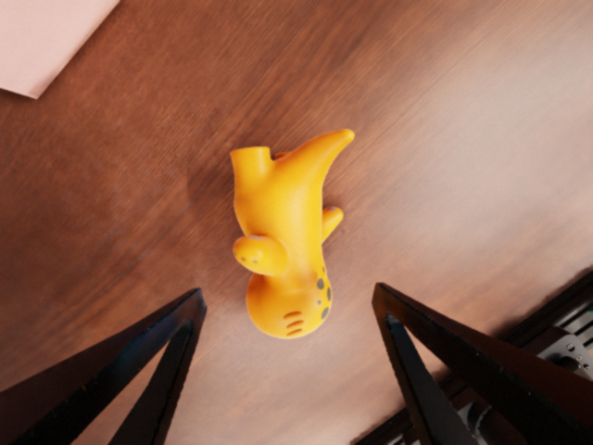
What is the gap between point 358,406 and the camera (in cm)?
22.1

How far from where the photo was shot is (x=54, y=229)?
16.0 centimetres

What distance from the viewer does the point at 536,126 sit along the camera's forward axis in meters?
0.160

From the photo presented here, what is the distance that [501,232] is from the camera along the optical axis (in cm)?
18.0

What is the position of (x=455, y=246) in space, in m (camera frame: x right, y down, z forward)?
(0.152, 0.023, 0.181)

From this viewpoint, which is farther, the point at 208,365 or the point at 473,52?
the point at 208,365

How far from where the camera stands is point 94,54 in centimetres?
13.5

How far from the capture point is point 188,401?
0.681 ft

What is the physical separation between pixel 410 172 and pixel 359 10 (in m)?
0.125

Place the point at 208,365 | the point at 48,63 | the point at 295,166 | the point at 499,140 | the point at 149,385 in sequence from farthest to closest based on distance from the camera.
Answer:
the point at 208,365 > the point at 499,140 > the point at 48,63 > the point at 295,166 > the point at 149,385

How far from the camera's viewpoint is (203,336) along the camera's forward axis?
190 millimetres

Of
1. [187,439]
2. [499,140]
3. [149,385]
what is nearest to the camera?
[149,385]

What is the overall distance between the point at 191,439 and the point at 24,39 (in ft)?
1.239

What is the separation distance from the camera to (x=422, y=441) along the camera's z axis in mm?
65

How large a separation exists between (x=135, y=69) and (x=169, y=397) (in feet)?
0.657

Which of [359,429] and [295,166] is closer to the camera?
[295,166]

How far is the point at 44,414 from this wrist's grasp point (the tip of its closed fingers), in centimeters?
7.5

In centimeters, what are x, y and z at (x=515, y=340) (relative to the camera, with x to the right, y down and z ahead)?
(23.4, 12.6, 20.2)

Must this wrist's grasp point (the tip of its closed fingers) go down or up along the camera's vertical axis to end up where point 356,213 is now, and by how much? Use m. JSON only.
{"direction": "up", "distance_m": 0.044}

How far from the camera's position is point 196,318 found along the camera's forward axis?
0.277ft

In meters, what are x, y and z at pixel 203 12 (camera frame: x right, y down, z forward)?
(-0.065, -0.147, 0.132)

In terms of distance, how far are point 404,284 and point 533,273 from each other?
133mm

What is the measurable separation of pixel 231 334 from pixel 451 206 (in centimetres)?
24.4

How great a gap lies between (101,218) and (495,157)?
341mm

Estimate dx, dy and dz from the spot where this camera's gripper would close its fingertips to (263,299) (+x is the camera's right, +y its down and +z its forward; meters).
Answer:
(-0.019, 0.014, 0.028)

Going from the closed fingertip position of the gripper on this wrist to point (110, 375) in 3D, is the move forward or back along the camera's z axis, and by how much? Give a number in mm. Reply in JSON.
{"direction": "back", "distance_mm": 52}

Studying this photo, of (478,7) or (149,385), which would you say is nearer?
(149,385)
